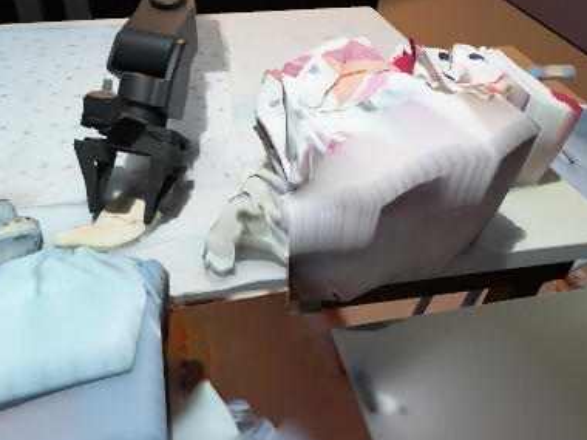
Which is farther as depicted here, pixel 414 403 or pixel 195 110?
pixel 195 110

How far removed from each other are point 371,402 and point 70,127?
53.5cm

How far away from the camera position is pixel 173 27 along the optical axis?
58.3cm

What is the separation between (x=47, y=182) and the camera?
0.652 meters

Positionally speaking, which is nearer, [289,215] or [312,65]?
[289,215]

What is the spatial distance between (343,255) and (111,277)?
0.198 m

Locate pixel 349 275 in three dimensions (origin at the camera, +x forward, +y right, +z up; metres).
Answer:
(0.510, 0.052, -0.052)

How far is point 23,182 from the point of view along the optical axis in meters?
0.649

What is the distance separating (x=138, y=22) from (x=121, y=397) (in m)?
0.390

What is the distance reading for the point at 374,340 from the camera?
561mm

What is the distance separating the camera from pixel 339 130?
1.713 ft

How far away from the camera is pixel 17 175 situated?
0.659 metres

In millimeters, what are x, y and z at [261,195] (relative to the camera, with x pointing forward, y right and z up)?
(563, -32, 25)

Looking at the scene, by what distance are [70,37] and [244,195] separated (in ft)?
1.991

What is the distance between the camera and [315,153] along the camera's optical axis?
0.509 m

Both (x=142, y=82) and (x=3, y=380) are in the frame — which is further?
(x=142, y=82)

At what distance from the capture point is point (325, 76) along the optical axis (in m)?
0.574
